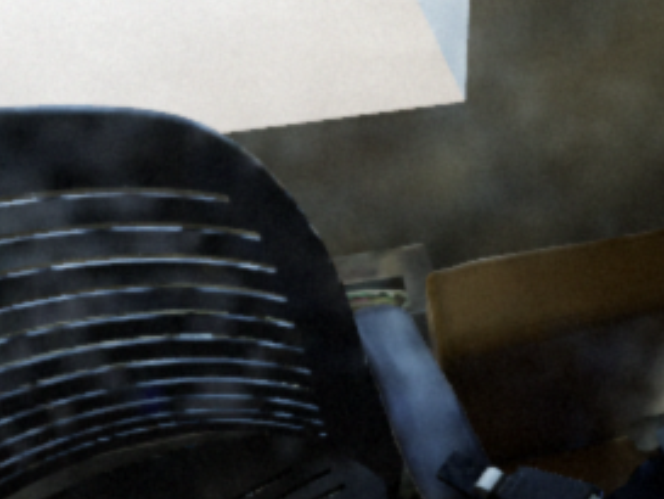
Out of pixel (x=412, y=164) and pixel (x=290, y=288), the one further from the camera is pixel (x=412, y=164).
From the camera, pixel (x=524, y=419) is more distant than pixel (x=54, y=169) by 0.146 metres.
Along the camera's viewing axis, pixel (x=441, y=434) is 0.427 metres out.
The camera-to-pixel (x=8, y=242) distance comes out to 0.543 metres.
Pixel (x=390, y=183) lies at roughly 0.753 metres from the camera.
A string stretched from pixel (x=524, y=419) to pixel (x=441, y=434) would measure 0.285 metres.
